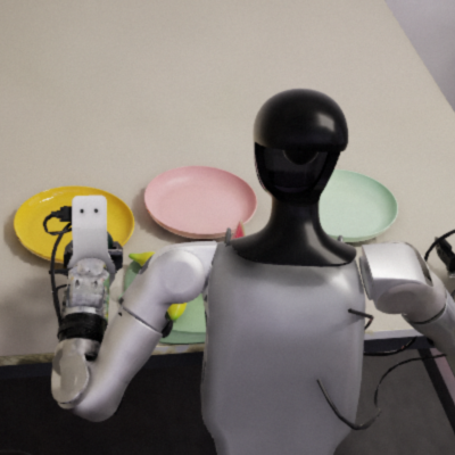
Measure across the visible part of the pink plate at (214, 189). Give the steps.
Real span ≈ 19.1 cm
Edges: (144, 202), (256, 202)
Apparent span = 256 - 144 = 112 px
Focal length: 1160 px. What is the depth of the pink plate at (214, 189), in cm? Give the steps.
Depth = focal length · real span / apparent span = 1160 · 19.1 / 112 = 197.8 cm
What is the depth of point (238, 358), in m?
1.422
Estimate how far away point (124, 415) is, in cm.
263.1
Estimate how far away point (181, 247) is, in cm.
143.0
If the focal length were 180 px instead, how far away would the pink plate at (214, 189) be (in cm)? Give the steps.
Depth = focal length · real span / apparent span = 180 · 19.1 / 112 = 30.7 cm
